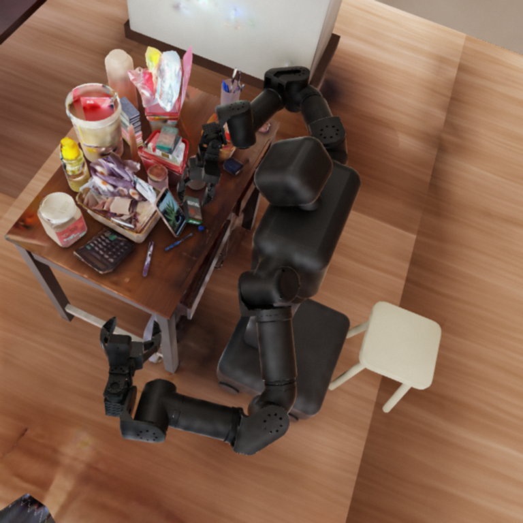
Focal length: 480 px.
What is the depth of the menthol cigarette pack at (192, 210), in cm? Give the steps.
True span ≈ 9.7 cm
Edges: (190, 196), (194, 224)
Span in pixels = √((194 − 190)² + (224 − 196)²) = 28 px
Depth = focal length × true span / span in pixels = 480 × 9.7 / 28 = 166.3 cm
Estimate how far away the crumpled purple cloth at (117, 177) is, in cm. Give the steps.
True span ≈ 12.3 cm
Edges: (94, 182), (134, 175)
Span in pixels = √((134 − 94)² + (182 − 175)²) = 41 px
Depth = focal length × true span / span in pixels = 480 × 12.3 / 41 = 144.0 cm
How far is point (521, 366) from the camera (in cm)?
240.1
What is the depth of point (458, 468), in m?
2.133
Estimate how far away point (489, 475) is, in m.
2.137
